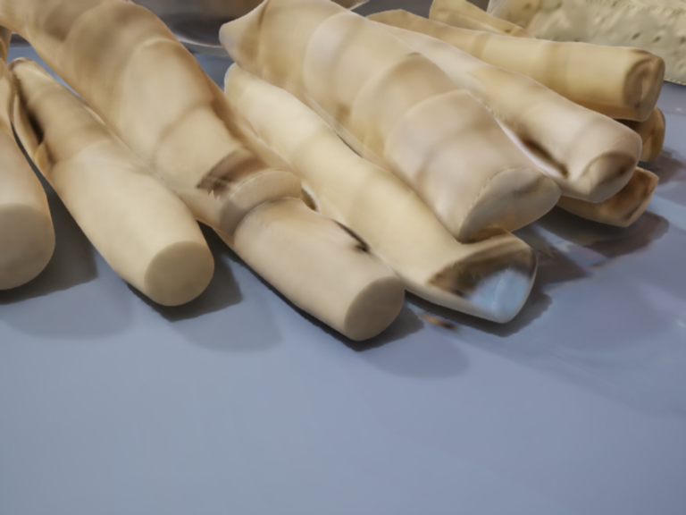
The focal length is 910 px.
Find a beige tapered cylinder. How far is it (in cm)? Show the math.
Position in the image: (362, 104)
Edges: (358, 153), (432, 60)
Span in pixels = √((432 − 358)² + (153 − 60)²) = 119 px
Actual span ≈ 3.1 cm
Distance from the camera = focal length × actual span / span in pixels = 910 × 3.1 / 119 = 23.7 cm
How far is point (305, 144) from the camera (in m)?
0.240
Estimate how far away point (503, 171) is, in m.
0.208
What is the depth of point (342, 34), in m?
0.247
